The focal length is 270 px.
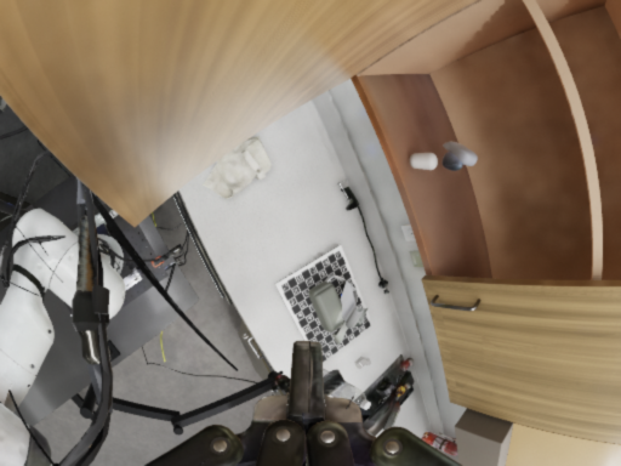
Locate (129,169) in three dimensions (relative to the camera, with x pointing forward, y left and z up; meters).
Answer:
(0.112, 0.090, 0.032)

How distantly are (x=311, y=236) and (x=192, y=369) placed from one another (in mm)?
1256

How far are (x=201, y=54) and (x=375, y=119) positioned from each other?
1.578ft

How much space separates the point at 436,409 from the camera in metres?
1.295

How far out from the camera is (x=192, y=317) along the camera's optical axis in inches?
60.22

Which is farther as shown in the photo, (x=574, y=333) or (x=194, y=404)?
(x=194, y=404)

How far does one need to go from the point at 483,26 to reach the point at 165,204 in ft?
5.505

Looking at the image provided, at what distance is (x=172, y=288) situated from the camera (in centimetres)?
77.7

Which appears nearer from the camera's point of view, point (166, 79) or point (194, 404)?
point (166, 79)

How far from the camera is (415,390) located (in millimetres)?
1307

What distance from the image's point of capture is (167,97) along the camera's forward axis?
0.262 feet

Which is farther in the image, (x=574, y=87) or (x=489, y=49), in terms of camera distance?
(x=489, y=49)

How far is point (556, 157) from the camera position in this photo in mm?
453

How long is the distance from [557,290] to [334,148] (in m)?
0.933

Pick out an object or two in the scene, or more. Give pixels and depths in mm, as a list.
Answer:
- grey-green rounded box (325, 308): 904 mm

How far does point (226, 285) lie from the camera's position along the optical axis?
82.4cm

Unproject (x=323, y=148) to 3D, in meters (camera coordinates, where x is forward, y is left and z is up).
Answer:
(1.049, -0.051, 0.335)

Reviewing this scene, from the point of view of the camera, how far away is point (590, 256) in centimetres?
44.7
